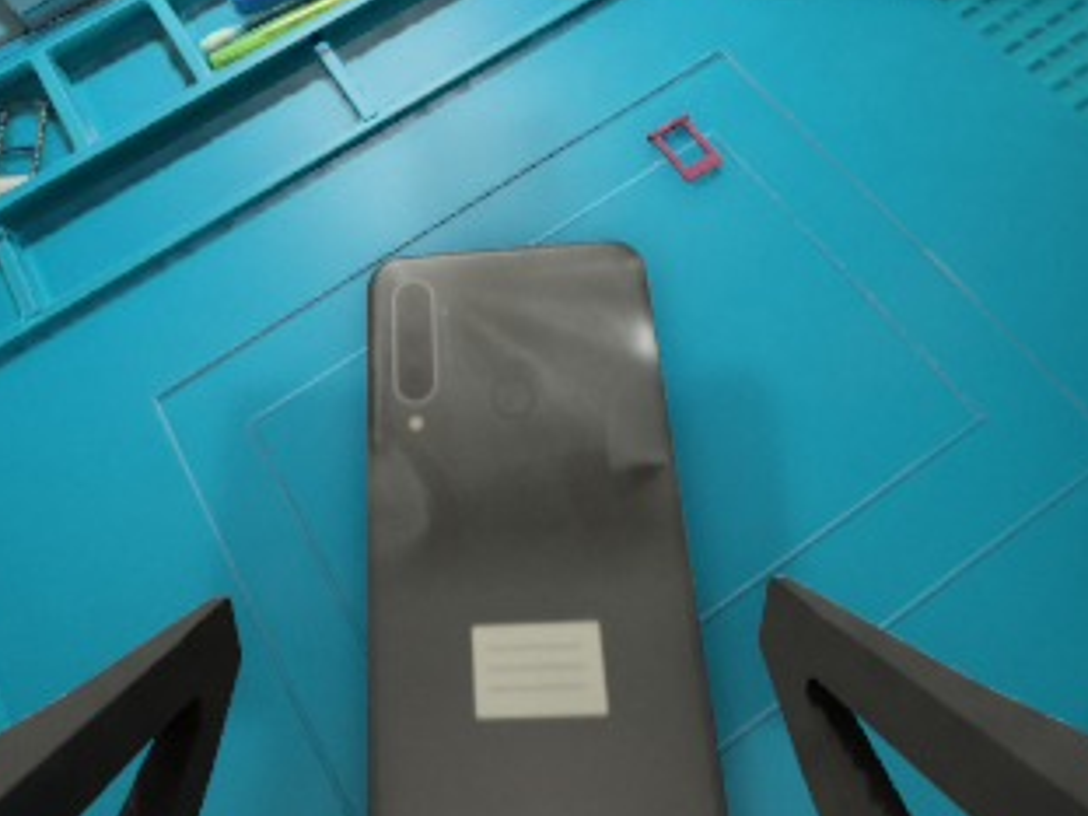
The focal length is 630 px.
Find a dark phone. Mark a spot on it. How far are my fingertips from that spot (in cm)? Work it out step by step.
Where the fingertips would meet: at (494, 617), depth ~ 10.5 cm
Dark phone: at (502, 551), depth ~ 14.6 cm
Ahead = object depth - fingertip depth = 14.6 - 10.5 = 4.1 cm
Right of the fingertips ~ 0.4 cm
Down from the fingertips ~ 0.3 cm
Straight-line distance = sqrt(ahead**2 + right**2 + down**2) = sqrt(4.1**2 + 0.4**2 + 0.3**2) = 4.1 cm
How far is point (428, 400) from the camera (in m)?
0.16
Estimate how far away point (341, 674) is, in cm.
14.9
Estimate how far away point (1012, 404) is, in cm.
15.4
